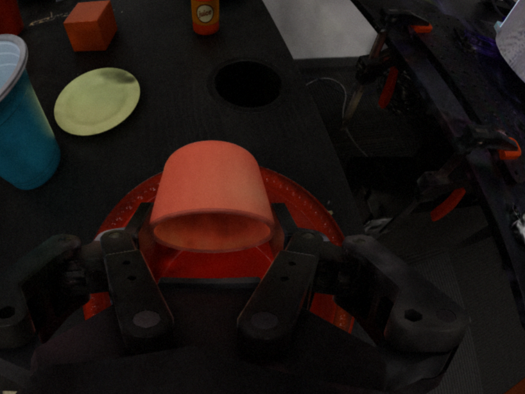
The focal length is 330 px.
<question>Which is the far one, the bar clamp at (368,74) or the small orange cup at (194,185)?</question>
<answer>The bar clamp</answer>
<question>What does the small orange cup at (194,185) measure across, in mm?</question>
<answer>Roughly 49 millimeters</answer>
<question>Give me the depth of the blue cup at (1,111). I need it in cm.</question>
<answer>Roughly 19.3 centimeters</answer>
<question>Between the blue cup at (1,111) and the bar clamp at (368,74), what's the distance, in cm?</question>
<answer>Roughly 45.2 centimeters</answer>
